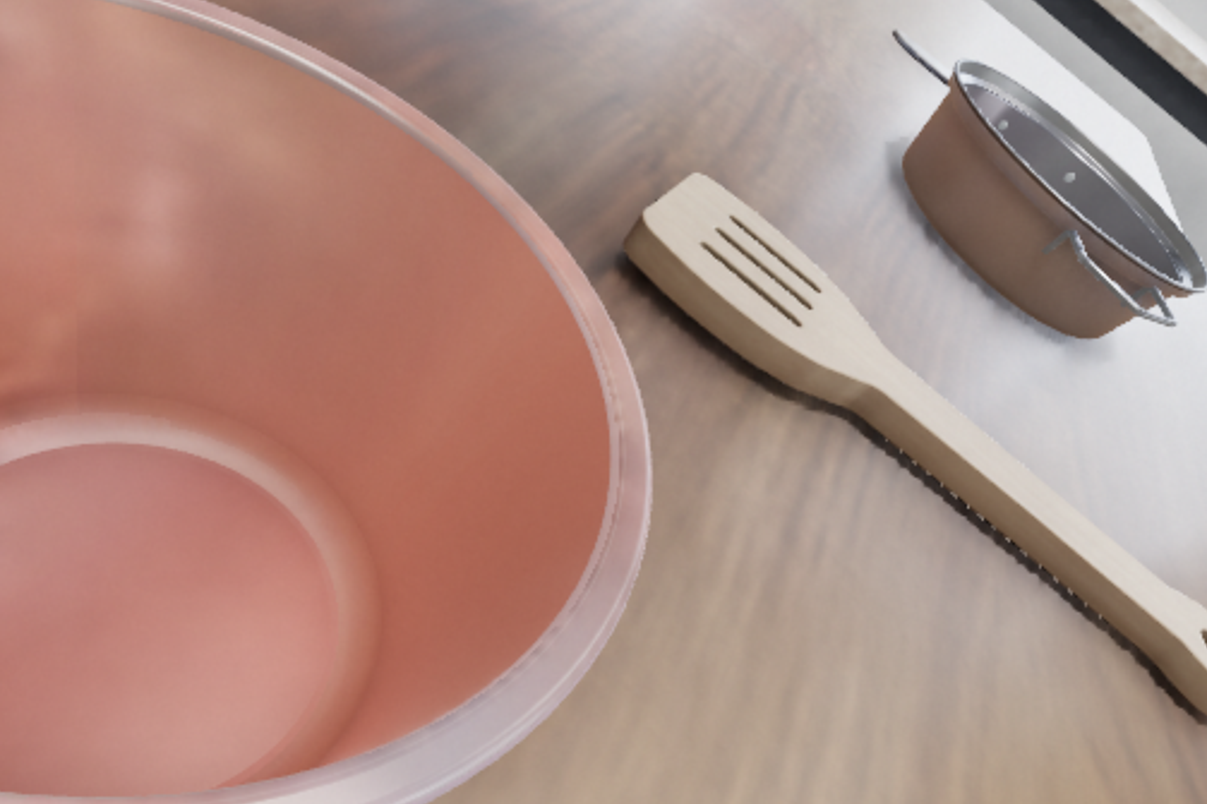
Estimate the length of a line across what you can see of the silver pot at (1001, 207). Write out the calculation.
Physical size ≈ 9.0 cm
Edge pixels: (931, 116), (1171, 326)
Size in pixels = √((1171 − 931)² + (326 − 116)²) = 319 px
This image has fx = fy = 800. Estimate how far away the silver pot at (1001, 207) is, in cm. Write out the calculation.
Depth = focal length × physical size / size in pixels = 800 × 9.0 / 319 = 22.6 cm
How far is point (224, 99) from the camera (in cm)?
6.0
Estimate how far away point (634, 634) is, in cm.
10.2
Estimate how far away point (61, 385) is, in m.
0.07
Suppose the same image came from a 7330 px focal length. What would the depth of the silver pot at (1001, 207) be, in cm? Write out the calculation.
Depth = focal length × physical size / size in pixels = 7330 × 9.0 / 319 = 206.8 cm
